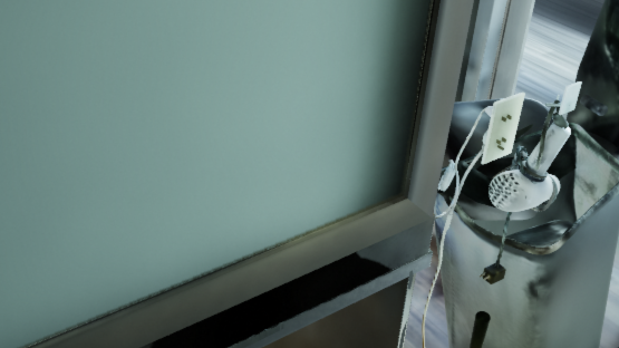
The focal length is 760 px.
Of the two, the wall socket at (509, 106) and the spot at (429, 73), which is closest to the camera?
Should be the spot at (429, 73).
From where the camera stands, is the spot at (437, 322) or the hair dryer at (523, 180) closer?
Pretty sure it's the hair dryer at (523, 180).
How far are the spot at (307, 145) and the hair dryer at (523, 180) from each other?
They're about 0.58 m apart.
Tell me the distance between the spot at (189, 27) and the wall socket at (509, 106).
They're about 0.62 m apart.
